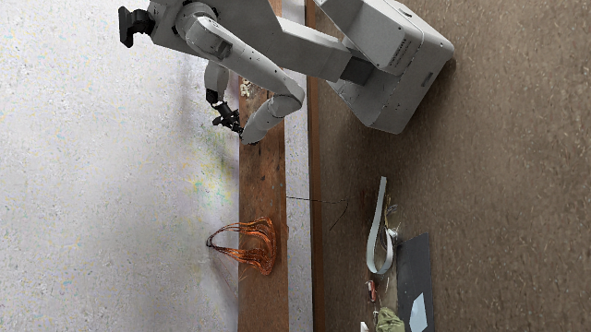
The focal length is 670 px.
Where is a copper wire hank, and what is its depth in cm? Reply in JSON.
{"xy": [270, 231], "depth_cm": 302.9}
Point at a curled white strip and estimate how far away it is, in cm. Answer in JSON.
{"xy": [368, 251], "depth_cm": 323.3}
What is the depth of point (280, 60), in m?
2.801
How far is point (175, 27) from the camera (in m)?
2.514
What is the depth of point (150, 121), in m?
3.218
